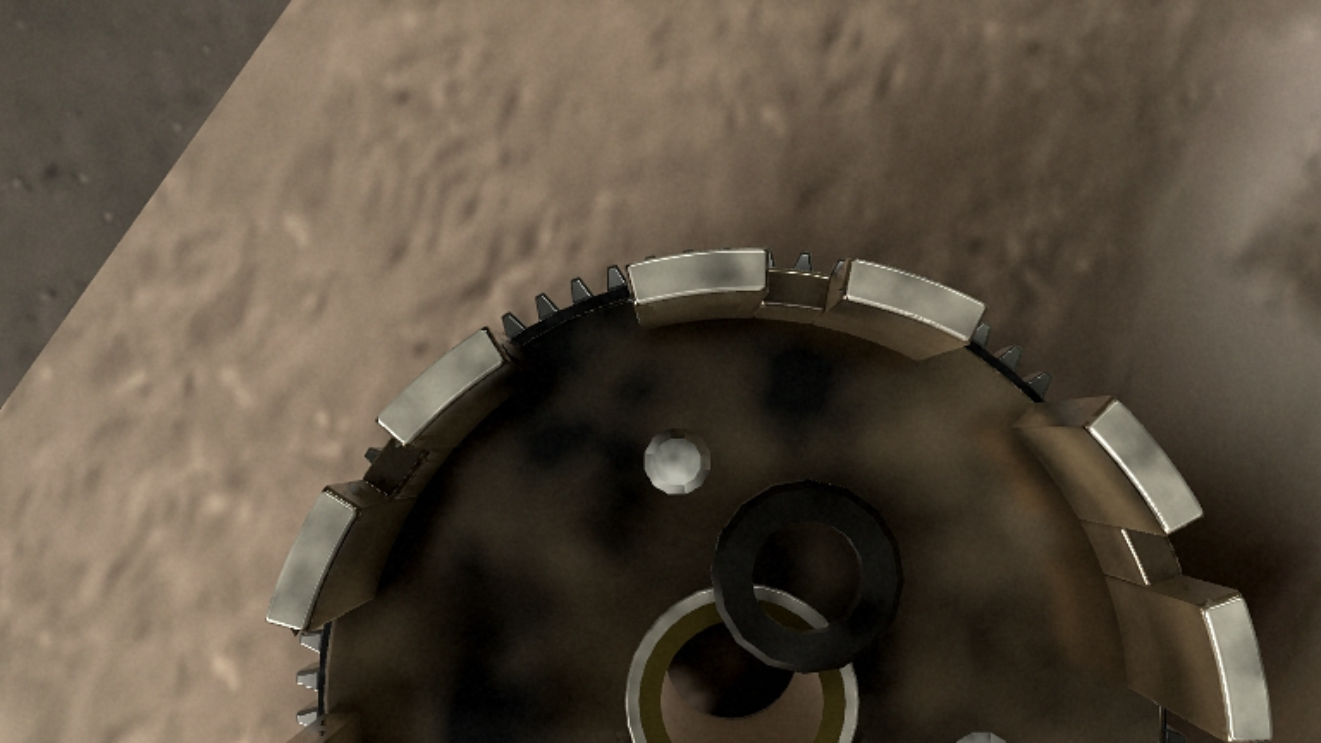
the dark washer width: 2.4 cm
